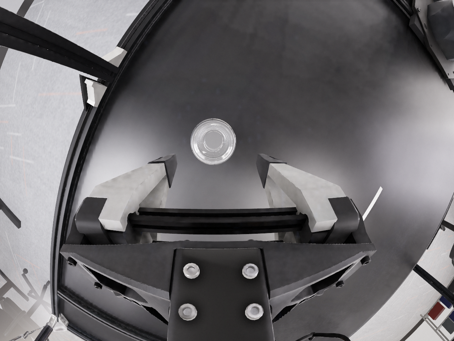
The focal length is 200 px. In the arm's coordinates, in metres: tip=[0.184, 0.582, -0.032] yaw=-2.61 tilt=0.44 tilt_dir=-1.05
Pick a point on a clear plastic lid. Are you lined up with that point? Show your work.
Clear plastic lid: pixel (209, 148)
Where the gripper would land: (216, 157)
Error right in the image ≈ -0.008 m
Error up in the image ≈ 0.010 m
Image right, in the arm's axes = (cos(yaw), sin(yaw)) = (cos(-2.61), sin(-2.61)) = (-0.862, -0.507)
Image up, in the arm's axes = (-sin(yaw), cos(yaw)) = (0.507, -0.862)
Move = error right × image right + error up × image up = -0.008 × (-0.862, -0.507) + 0.010 × (0.507, -0.862) = (0.012, -0.005) m
New position = tip + move = (0.184, 0.582) + (0.012, -0.005) = (0.196, 0.577) m
Length of the move = √(0.012² + (-0.005)²) = 0.013 m
Lined up (within 0.02 m)? 0.013 < 0.02, so yes
